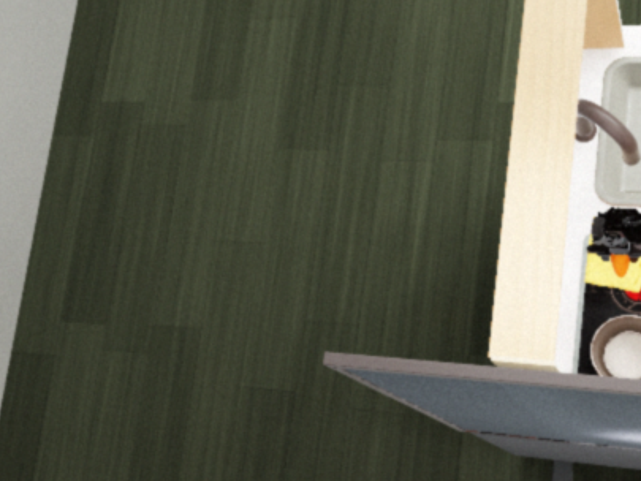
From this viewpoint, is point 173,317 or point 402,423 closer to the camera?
point 402,423

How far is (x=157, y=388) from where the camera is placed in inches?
104.21

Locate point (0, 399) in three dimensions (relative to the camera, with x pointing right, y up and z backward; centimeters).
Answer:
(-80.9, -40.2, -277.5)

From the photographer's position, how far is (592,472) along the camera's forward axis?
89.58 inches

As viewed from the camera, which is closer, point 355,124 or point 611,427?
point 611,427

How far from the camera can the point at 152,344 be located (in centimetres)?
268.2

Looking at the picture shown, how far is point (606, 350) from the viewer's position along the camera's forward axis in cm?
181.2

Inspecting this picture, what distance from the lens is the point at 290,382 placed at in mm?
2541

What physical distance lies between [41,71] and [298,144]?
730mm

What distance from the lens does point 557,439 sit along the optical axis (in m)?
1.782

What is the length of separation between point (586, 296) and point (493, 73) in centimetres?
87.3

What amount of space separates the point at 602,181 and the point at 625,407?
0.725 metres

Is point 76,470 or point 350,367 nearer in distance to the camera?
point 350,367

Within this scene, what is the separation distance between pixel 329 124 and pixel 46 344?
0.903 meters

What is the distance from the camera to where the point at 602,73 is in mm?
1947

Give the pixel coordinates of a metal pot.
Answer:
[610, 344]

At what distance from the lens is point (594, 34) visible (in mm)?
1907

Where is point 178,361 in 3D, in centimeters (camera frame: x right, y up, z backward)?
(-34.3, -29.1, -264.8)
